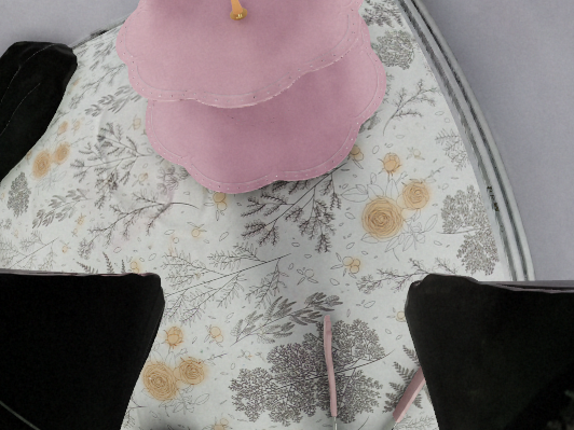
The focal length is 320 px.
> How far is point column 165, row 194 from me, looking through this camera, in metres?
Somewhere near 0.315 m.
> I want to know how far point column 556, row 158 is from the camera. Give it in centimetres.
The camera is 23.7 cm from point column 556, row 158.
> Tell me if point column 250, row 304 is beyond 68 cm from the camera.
No.
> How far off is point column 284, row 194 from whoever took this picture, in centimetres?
It's 30.3 cm away.
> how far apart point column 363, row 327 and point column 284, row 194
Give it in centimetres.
My estimate is 14.5 cm.
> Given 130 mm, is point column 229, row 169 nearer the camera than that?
No.
